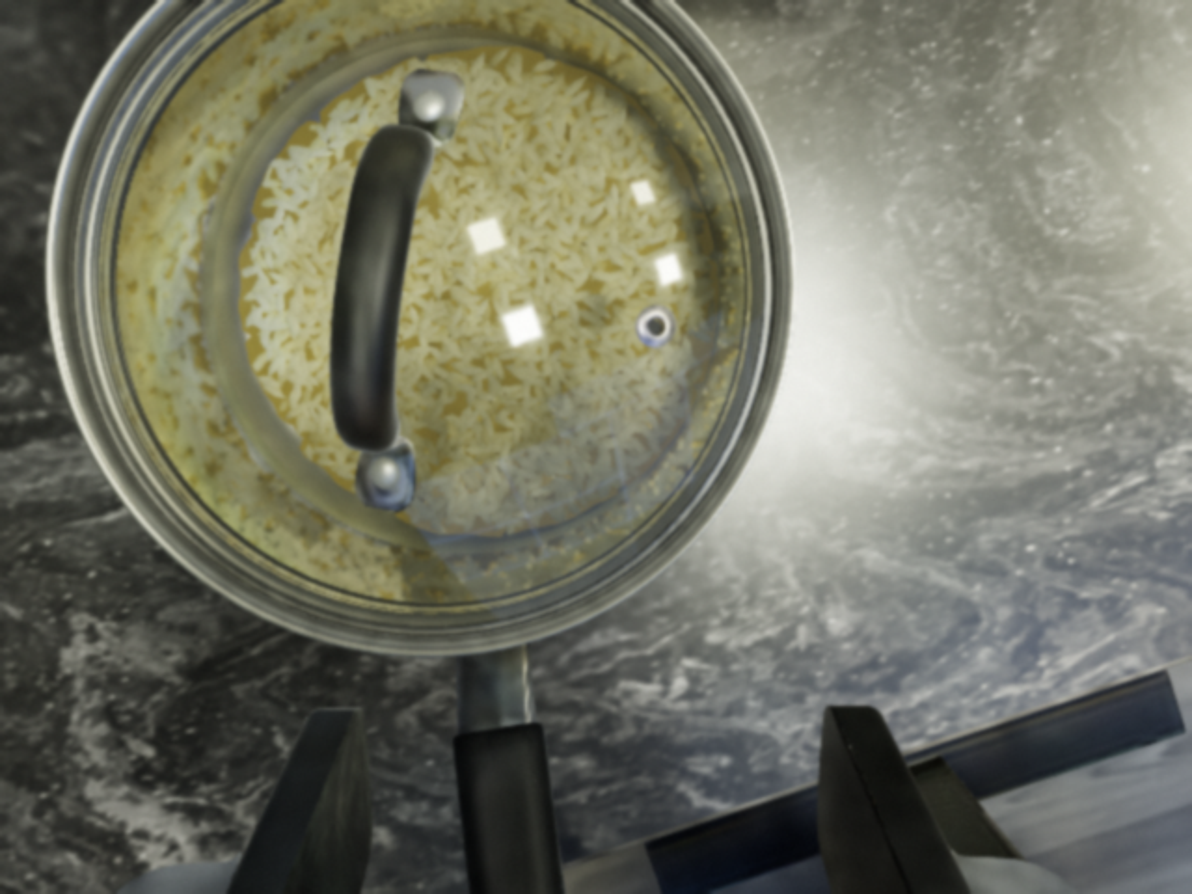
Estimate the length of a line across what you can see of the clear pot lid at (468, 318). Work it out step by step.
Real size ≈ 16.6 cm
Edge pixels: (74, 318), (772, 318)
Apparent size = 772 - 74 = 698 px
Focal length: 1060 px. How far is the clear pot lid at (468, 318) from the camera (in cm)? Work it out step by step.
Distance from the camera = focal length * real size / apparent size = 1060 * 16.6 / 698 = 25.2 cm
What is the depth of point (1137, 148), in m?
0.34
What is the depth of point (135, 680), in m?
0.36
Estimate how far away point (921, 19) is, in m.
0.34
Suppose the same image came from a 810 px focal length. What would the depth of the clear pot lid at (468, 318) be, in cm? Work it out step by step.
Distance from the camera = focal length * real size / apparent size = 810 * 16.6 / 698 = 19.3 cm
